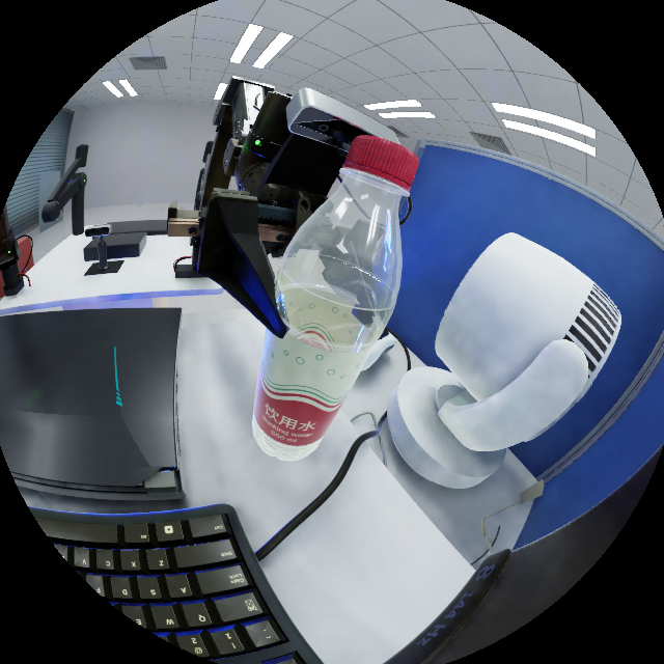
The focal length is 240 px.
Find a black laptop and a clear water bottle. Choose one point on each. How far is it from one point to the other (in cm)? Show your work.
Black laptop: at (84, 419), depth ≈ 10.6 cm
Clear water bottle: at (356, 294), depth ≈ 9.6 cm
Gap in the image plane ≈ 21.5 cm
Depth gap = 10.6 - 9.6 = 1.0 cm
Total distance = √(gap in the image plane² + depth gap²) = √(21.5² + 1.0²) = 21.5 cm
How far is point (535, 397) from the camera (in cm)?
12.8
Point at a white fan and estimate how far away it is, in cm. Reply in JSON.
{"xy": [526, 350], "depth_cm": 15.0}
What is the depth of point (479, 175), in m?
0.322
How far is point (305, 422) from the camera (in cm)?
14.4
